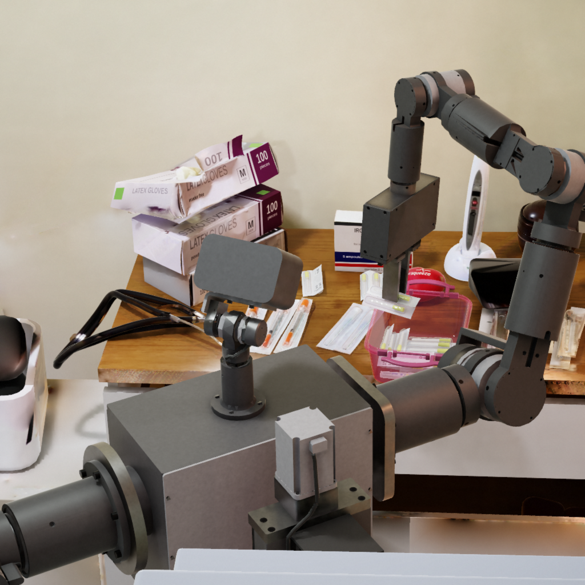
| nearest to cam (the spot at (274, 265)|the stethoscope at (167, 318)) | The spot at (274, 265) |
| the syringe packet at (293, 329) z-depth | 2.71 meters |
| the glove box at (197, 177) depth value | 2.75 meters |
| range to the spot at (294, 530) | 2.03 meters |
